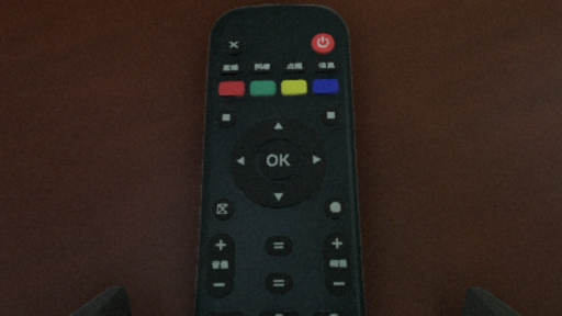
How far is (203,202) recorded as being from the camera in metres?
0.128

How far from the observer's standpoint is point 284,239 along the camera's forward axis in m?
0.122

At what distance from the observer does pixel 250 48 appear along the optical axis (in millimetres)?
145

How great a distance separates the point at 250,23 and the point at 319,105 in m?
0.035

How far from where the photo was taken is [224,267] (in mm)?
120

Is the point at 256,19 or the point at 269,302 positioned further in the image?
the point at 256,19

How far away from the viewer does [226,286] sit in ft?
0.388

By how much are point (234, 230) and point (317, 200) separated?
2.3cm

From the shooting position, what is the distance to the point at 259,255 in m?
0.122

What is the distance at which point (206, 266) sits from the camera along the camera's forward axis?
0.120 meters

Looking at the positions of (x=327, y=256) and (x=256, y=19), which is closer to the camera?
(x=327, y=256)

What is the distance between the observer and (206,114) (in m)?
0.138

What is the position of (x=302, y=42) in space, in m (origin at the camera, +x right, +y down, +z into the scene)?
(0.006, -0.034, 0.145)

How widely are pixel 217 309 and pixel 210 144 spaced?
0.143 ft

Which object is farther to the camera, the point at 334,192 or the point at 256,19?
the point at 256,19

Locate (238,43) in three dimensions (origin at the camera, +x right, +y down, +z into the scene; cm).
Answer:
(-1.2, -3.4, 14.5)
